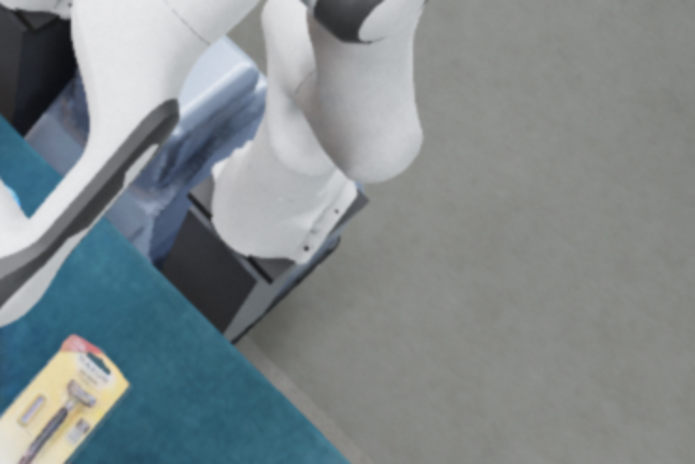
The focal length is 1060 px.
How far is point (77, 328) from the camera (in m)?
1.358
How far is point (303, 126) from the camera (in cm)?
125.8
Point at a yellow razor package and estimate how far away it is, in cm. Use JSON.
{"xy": [75, 416], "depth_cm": 130.3}
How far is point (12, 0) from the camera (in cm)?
153.6
